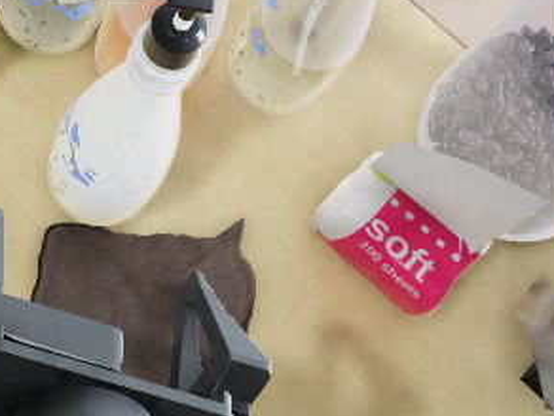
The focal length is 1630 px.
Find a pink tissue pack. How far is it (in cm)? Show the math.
Position in the image: (427, 196)
Endpoints: (373, 154), (474, 262)
Size in pixels = √((474 − 373)² + (262 − 154)²) = 148 px
True size ≈ 9.4 cm
Distance = focal length × true size / size in pixels = 1630 × 9.4 / 148 = 103.5 cm
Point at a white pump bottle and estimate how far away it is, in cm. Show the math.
Position in the image: (122, 109)
Endpoints: (74, 102), (174, 152)
Size in pixels = √((174 − 74)² + (152 − 102)²) = 112 px
True size ≈ 6.5 cm
Distance = focal length × true size / size in pixels = 1630 × 6.5 / 112 = 94.6 cm
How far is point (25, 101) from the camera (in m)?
1.05
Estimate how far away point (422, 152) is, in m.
1.01
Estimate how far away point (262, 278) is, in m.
1.05
